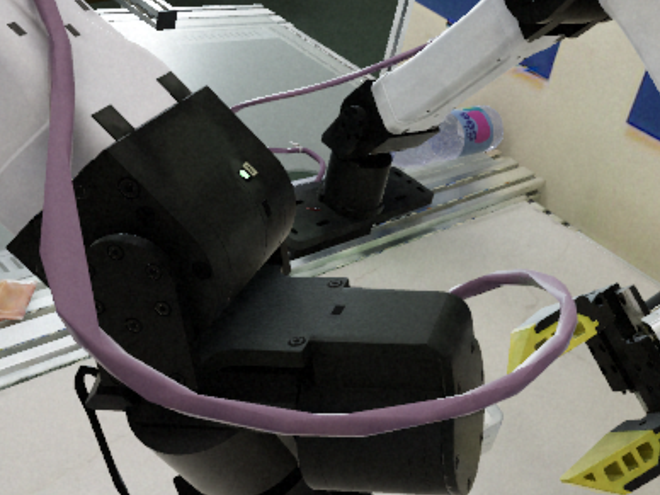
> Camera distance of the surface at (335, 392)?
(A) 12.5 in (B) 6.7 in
(A)
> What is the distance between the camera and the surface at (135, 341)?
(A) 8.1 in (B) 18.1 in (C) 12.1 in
(C)
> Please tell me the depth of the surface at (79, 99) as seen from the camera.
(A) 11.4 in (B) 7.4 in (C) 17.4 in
(A)
